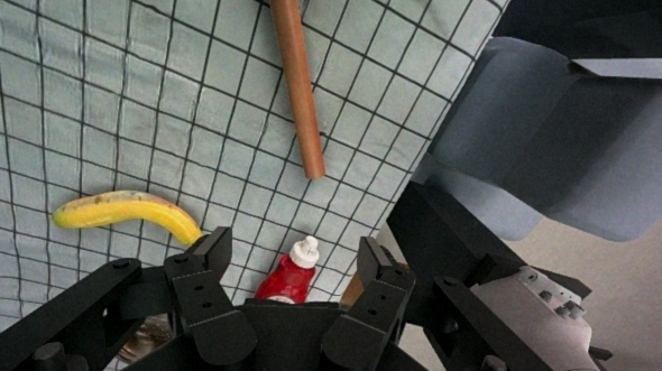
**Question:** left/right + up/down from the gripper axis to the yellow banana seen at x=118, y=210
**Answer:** Move the gripper 22.5 centimeters to the left and 3.0 centimeters down.

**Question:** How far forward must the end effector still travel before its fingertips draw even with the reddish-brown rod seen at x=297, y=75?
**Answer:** It's 15.1 centimeters.

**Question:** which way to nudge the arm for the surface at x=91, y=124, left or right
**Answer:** Pretty sure it's left.

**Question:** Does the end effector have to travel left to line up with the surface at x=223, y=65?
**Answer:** yes

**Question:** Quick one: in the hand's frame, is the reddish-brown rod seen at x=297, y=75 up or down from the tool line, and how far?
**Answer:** Move the gripper 11.8 centimeters up.

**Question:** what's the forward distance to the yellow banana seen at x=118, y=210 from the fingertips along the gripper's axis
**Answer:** The yellow banana seen at x=118, y=210: 18.4 centimeters.

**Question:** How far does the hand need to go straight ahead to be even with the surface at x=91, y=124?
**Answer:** Approx. 19.0 centimeters.

